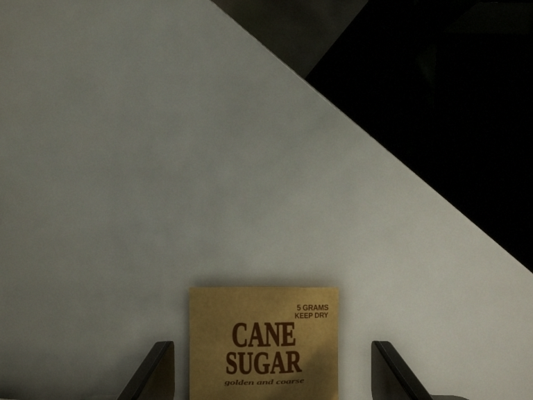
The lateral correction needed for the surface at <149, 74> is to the left.
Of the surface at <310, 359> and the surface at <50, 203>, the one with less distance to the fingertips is the surface at <310, 359>.
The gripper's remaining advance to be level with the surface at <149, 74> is 0.5 inches.
